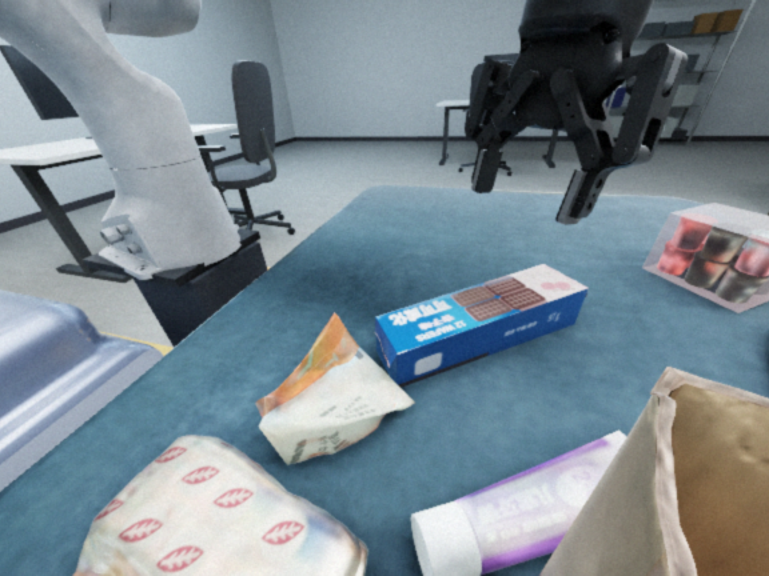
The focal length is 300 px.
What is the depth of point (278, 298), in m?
0.390
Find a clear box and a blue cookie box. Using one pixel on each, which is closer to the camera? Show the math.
Clear box: pixel (736, 279), depth ≈ 32.5 cm
Blue cookie box: pixel (501, 324), depth ≈ 27.4 cm
Comparison: 27.4 < 32.5
Answer: blue cookie box
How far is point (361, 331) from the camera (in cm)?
33.1
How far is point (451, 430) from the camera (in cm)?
23.3
